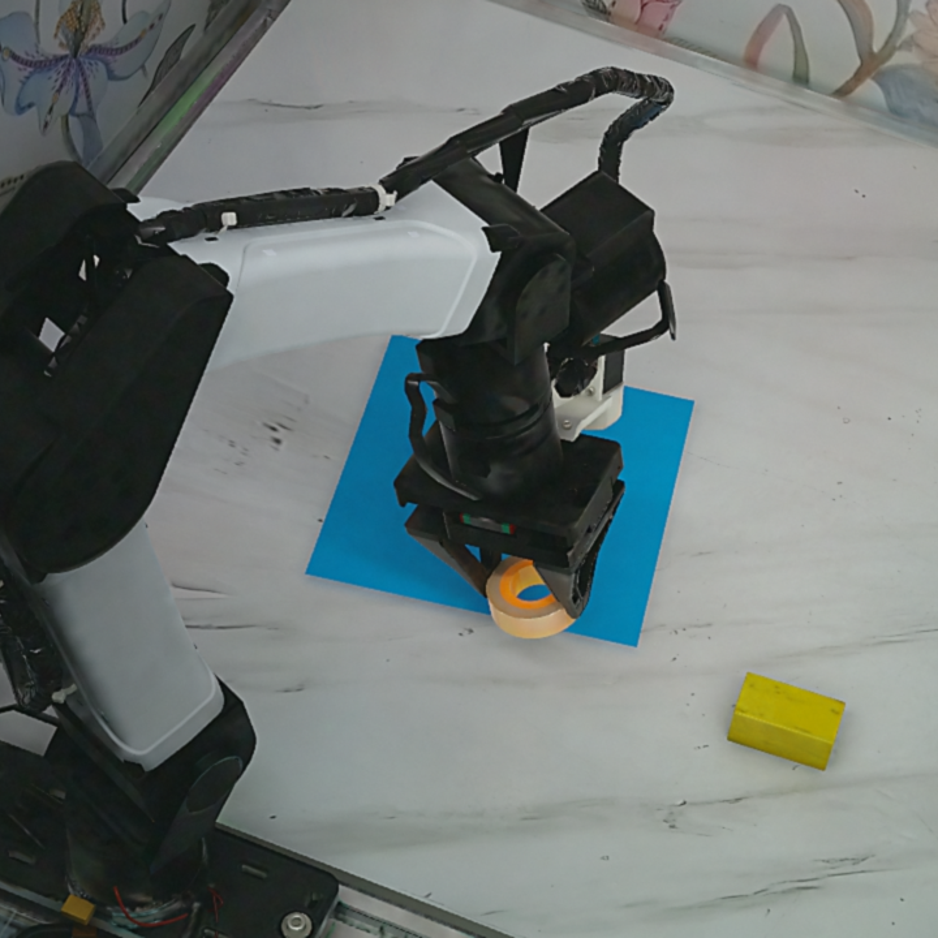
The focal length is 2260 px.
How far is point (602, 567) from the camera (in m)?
1.330
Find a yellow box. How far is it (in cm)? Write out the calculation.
Position in the image: (804, 738)
Edge pixels: (736, 705), (836, 737)
Apparent span = sqrt((836 - 736)^2 + (737 - 705)^2) = 105 px
Physical span: about 5.8 cm
Distance from the camera = focal length * physical span / apparent span = 2260 * 5.8 / 105 = 124.8 cm
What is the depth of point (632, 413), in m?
1.411
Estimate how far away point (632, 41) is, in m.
1.680
